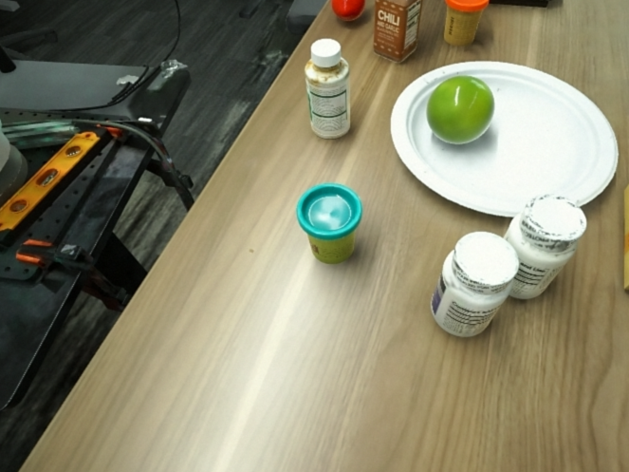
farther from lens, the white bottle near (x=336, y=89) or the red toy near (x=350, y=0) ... red toy
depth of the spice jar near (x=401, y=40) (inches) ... 19
